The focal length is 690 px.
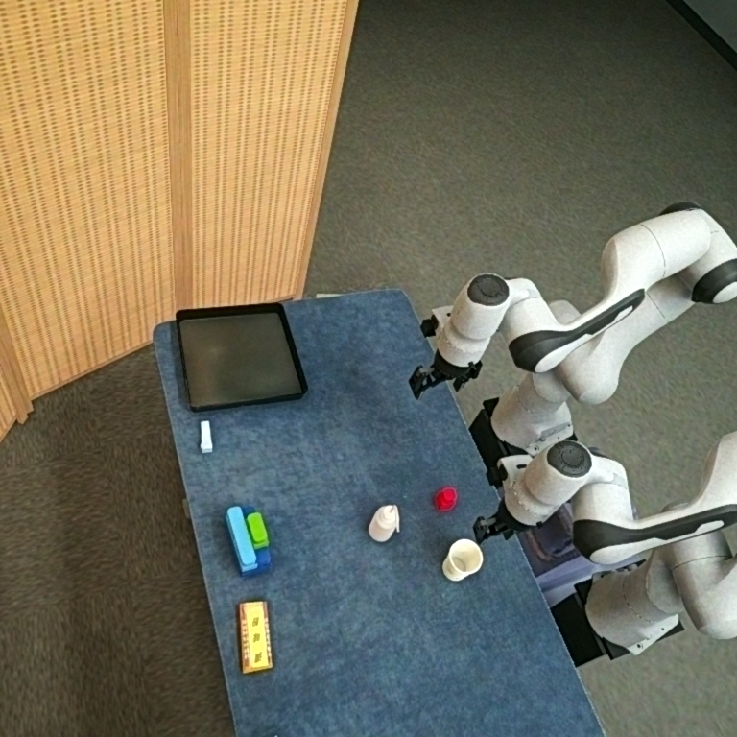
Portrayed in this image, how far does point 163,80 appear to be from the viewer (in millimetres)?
1743

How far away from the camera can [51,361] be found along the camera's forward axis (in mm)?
2257

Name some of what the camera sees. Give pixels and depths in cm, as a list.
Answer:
- black tray (255,339): 177.4 cm
- yellow box (256,642): 134.8 cm
- white paper cup (465,559): 153.6 cm
- light blue block (244,539): 140.0 cm
- dark blue long block (261,554): 141.0 cm

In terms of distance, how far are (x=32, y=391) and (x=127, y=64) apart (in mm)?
1179

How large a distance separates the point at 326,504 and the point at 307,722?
446mm

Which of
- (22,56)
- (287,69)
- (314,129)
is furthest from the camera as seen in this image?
(314,129)

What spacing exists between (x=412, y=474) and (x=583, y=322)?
631 mm

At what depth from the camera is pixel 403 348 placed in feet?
6.096

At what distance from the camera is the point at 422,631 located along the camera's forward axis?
1.446 meters

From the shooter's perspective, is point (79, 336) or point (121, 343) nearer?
point (79, 336)

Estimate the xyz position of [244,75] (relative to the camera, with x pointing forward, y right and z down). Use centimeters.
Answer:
(185.5, -33.6, -79.4)

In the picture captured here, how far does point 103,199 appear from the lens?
1898mm

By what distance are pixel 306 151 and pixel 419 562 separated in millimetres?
1345

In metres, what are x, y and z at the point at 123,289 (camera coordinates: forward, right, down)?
(2.231, -0.799, -0.258)

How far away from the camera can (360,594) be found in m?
1.463

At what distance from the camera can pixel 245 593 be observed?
1.416 meters

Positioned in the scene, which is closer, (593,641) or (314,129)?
(593,641)

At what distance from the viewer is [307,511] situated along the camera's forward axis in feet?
5.061
